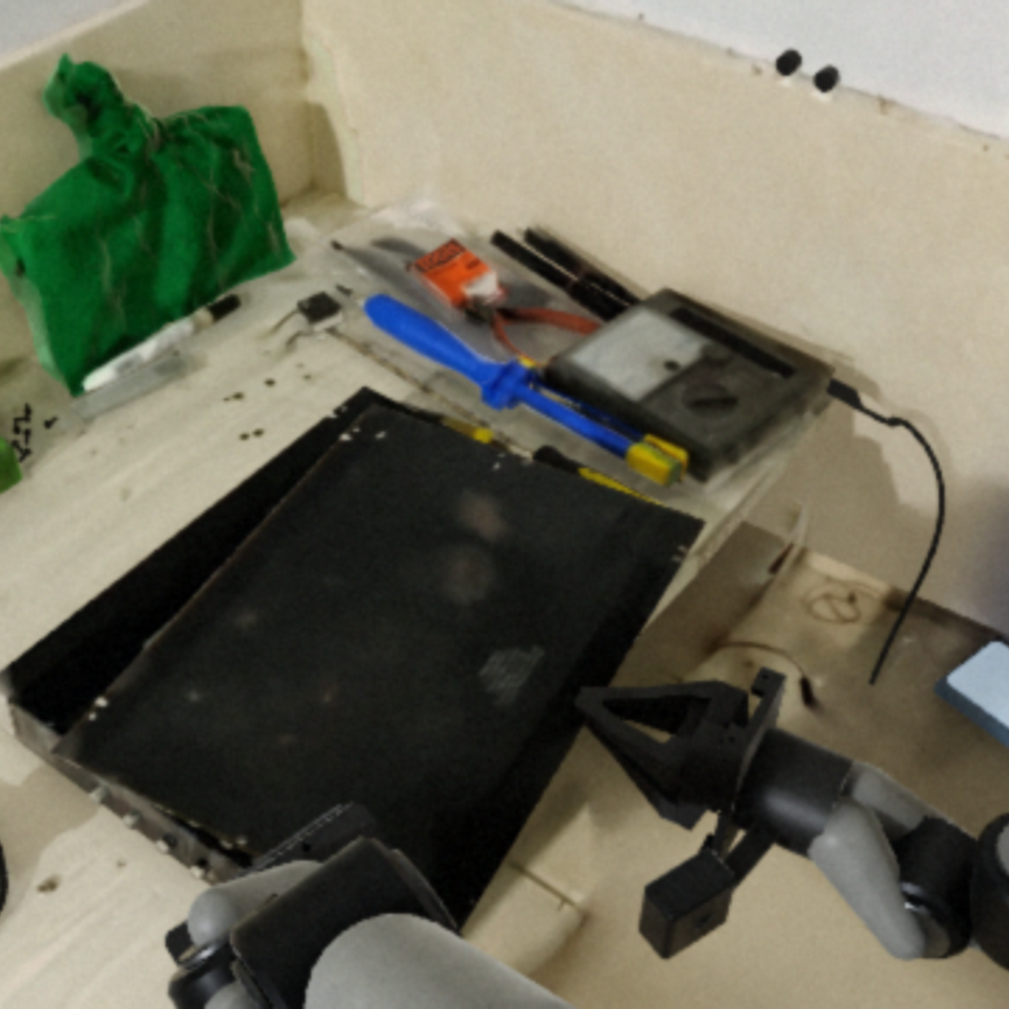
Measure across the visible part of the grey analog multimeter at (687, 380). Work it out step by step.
Real size: about 15.7 cm
Opposite edges: (602, 325), (776, 438)
Size in pixels = sqrt((776 - 602)^2 + (438 - 325)^2) = 207 px
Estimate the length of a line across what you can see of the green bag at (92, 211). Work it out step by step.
Real size: about 22.9 cm
Opposite edges: (0, 269), (248, 114)
Size in pixels = sqrt((248 - 0)^2 + (269 - 114)^2) = 292 px
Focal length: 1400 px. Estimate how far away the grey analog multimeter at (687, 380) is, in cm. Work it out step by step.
Depth = focal length * real size / size in pixels = 1400 * 15.7 / 207 = 106.2 cm
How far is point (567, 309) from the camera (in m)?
1.113
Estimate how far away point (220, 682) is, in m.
0.786
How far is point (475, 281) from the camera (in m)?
1.100
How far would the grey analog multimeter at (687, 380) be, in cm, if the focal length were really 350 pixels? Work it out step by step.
Depth = focal length * real size / size in pixels = 350 * 15.7 / 207 = 26.5 cm
